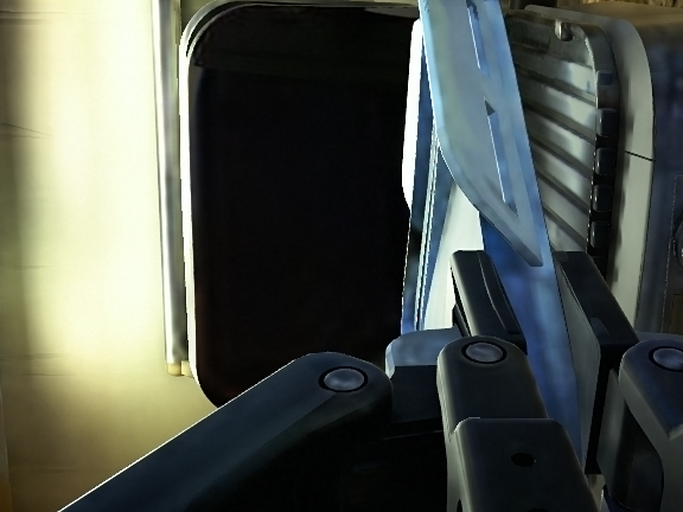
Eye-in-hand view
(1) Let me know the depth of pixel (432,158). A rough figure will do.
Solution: 0.30 m.
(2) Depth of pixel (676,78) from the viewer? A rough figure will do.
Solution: 0.41 m.
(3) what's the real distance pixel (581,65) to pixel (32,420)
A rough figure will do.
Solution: 0.60 m.
